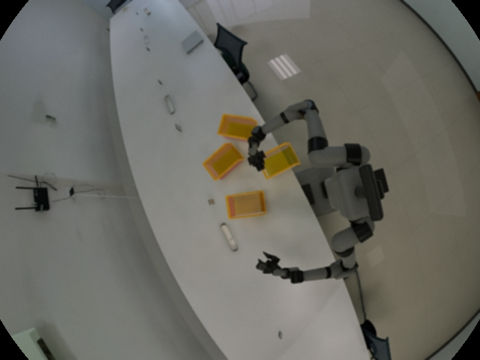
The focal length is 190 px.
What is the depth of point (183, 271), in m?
1.353
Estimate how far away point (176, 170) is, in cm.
141.8
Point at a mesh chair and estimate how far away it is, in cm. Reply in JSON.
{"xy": [369, 334], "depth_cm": 104.9}
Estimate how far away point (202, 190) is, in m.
1.357
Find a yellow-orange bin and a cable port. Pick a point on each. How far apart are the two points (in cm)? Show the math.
Yellow-orange bin: pixel (283, 163), depth ≈ 122.3 cm
Cable port: pixel (232, 241), depth ≈ 128.1 cm
Gap in the image plane ≈ 63.6 cm
Depth gap = 128.1 - 122.3 = 5.8 cm
Total distance = √(gap in the image plane² + depth gap²) = √(63.6² + 5.8²) = 63.9 cm
